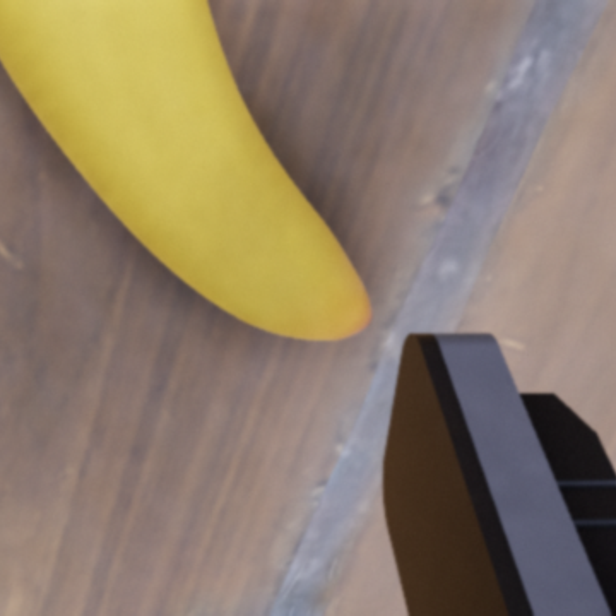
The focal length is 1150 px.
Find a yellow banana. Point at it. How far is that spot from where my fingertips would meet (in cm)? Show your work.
Where the fingertips would meet: at (67, 421), depth ~ 10.5 cm
Yellow banana: at (216, 223), depth ~ 20.7 cm
Ahead = object depth - fingertip depth = 20.7 - 10.5 = 10.2 cm
Right of the fingertips ~ 2.0 cm
Down from the fingertips ~ -2.5 cm
Straight-line distance = sqrt(ahead**2 + right**2 + down**2) = sqrt(10.2**2 + 2.0**2 + (-2.5)**2) = 10.7 cm
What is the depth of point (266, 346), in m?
0.276
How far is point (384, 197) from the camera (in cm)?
25.8
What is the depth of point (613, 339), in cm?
30.2
